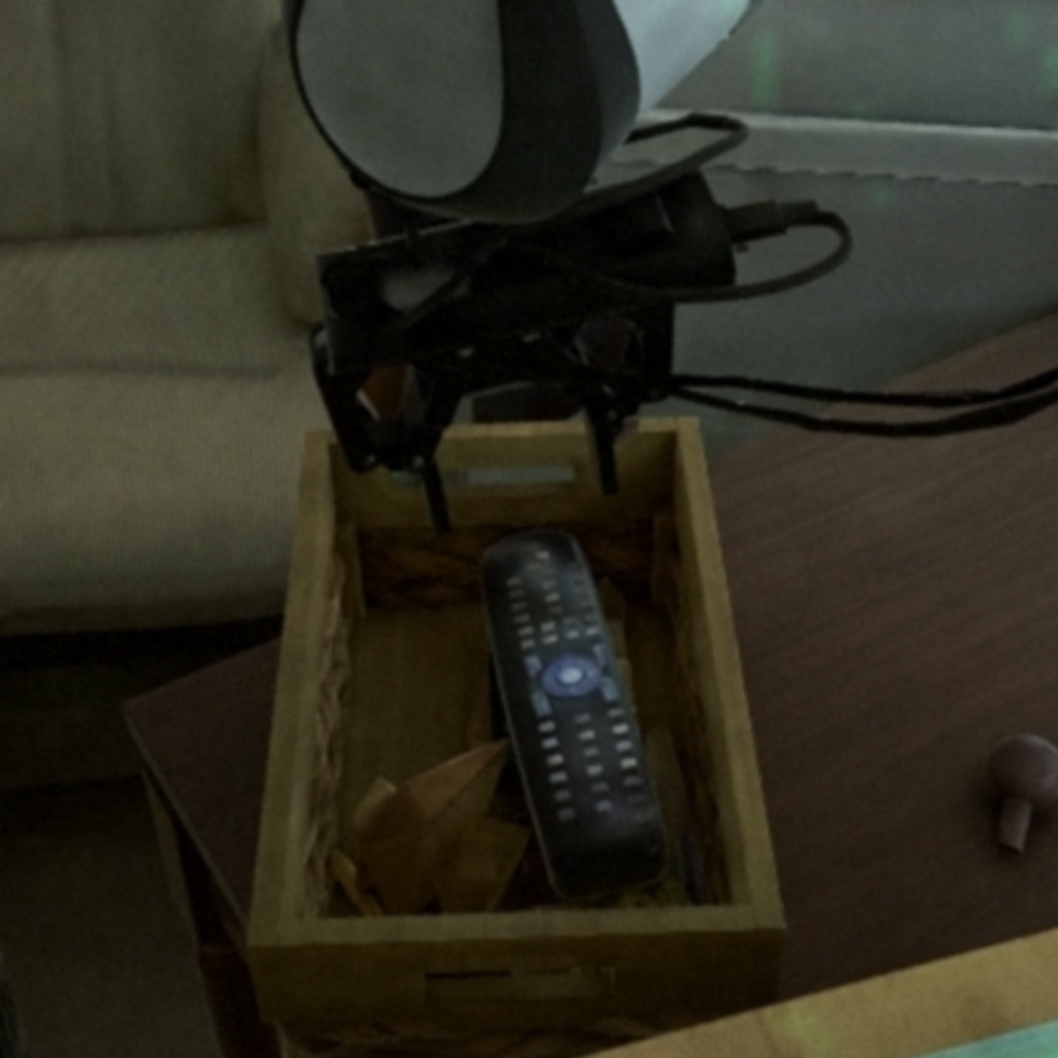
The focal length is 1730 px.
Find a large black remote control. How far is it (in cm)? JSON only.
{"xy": [542, 637], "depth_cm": 78.8}
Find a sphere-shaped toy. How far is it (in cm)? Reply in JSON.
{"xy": [1029, 762], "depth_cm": 78.8}
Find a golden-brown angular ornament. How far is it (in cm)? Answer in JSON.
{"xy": [415, 859], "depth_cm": 72.1}
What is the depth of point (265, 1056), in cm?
101.1
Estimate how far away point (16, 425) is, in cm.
123.9
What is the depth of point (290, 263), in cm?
130.1
